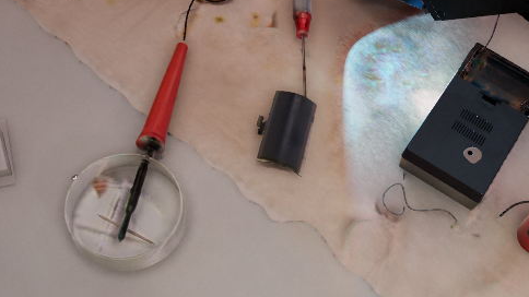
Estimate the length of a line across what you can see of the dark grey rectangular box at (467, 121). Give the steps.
Real size ≈ 7.3 cm
Opposite edges: (435, 102), (512, 148)
Apparent size = √((512 - 435)² + (148 - 102)²) = 90 px
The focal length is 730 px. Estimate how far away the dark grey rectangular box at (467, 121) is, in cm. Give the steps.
Distance = focal length · real size / apparent size = 730 · 7.3 / 90 = 59.2 cm
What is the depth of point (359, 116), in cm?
63.2
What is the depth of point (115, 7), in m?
0.65
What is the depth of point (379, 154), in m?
0.62
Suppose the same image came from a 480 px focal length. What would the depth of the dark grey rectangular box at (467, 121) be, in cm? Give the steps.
Distance = focal length · real size / apparent size = 480 · 7.3 / 90 = 38.9 cm
